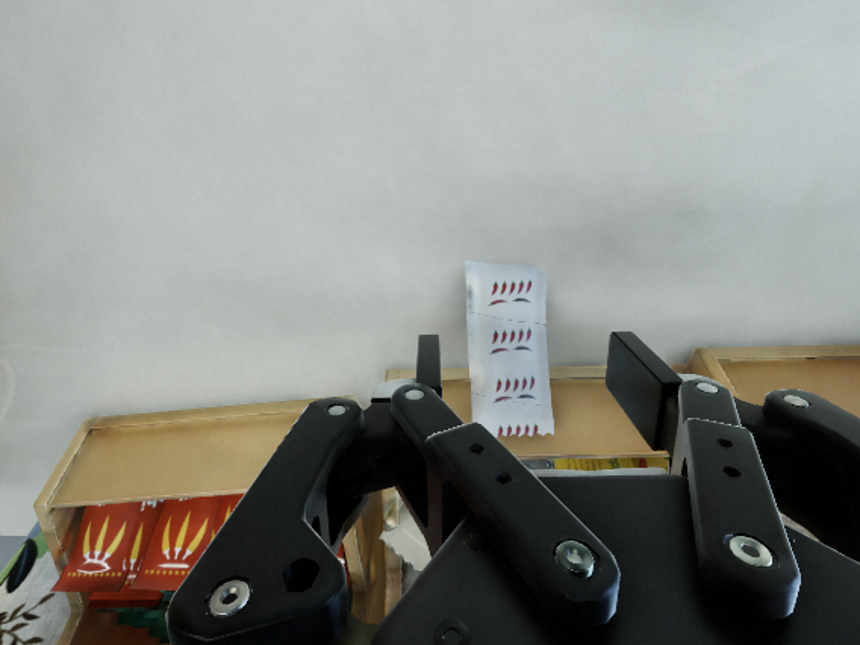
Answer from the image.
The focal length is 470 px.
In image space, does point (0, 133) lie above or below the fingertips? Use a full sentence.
In the photo, point (0, 133) is above the fingertips.
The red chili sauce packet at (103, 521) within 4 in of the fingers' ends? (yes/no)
No.
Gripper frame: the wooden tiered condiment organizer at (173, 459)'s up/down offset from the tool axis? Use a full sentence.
Aligning the fingers with the wooden tiered condiment organizer at (173, 459), as seen in the wrist camera, takes a vertical move of 3.7 in down.
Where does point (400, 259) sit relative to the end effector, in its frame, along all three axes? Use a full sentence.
Using the gripper's own axes, the move from the fingertips to point (400, 259) is 1.8 in left, 0.9 in up and 1.9 in forward.
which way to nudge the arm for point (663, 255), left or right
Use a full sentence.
To line up with point (663, 255), the gripper must shift right.
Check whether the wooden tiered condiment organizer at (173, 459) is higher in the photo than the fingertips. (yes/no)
No.
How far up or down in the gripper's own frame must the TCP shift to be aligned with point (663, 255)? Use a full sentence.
The up/down offset of point (663, 255) from the tool axis, in the gripper frame, is 0.9 in up.
